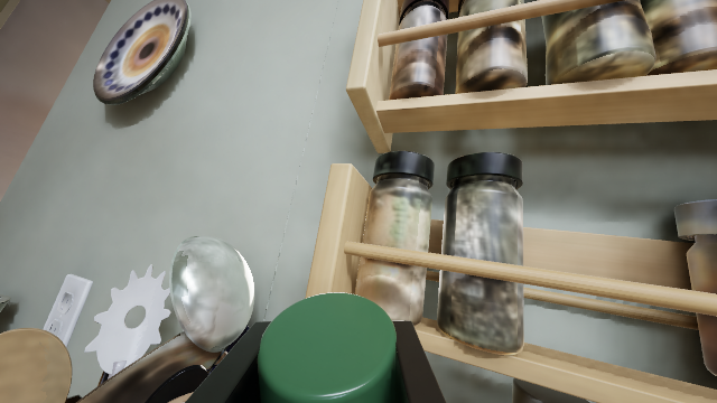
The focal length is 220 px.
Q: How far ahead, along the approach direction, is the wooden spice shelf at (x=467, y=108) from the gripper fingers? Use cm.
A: 9.0 cm
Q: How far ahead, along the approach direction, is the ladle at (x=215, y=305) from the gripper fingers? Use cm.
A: 8.7 cm
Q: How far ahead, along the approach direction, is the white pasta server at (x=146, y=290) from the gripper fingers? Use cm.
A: 16.6 cm
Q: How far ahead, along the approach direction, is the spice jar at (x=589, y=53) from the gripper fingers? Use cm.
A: 5.9 cm
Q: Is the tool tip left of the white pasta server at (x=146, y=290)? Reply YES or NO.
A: NO
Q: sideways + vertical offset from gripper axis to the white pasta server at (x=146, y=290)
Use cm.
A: left by 22.0 cm and down by 5.1 cm
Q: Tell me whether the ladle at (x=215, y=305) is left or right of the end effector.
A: left
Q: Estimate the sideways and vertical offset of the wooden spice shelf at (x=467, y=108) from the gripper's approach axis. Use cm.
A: right by 8.6 cm and up by 11.2 cm
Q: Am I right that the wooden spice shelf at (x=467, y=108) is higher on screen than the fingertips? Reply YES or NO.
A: YES
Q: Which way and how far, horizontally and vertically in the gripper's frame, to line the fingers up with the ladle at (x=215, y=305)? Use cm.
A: left by 9.4 cm and down by 2.9 cm
